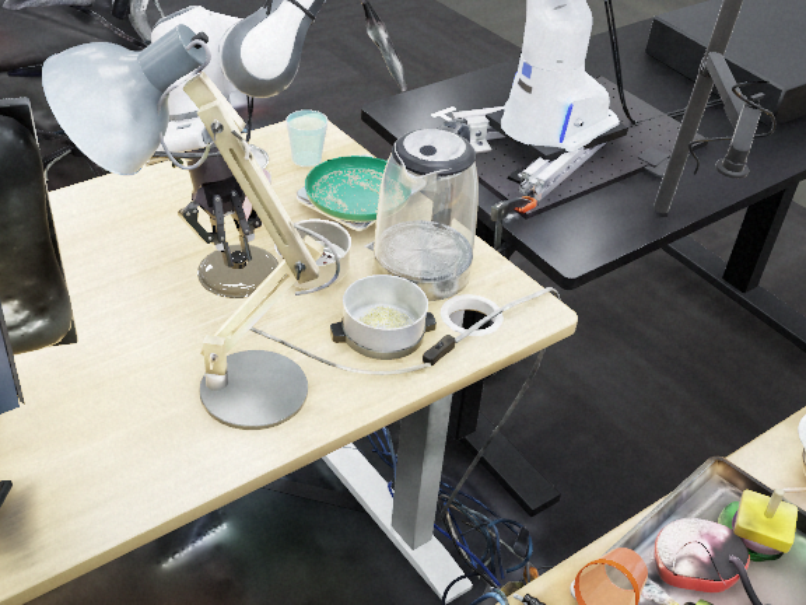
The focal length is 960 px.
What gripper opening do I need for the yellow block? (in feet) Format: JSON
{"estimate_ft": 0.2}
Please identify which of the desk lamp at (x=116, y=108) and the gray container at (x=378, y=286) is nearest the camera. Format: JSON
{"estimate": "desk lamp"}
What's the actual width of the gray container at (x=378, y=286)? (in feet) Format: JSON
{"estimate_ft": 0.4}
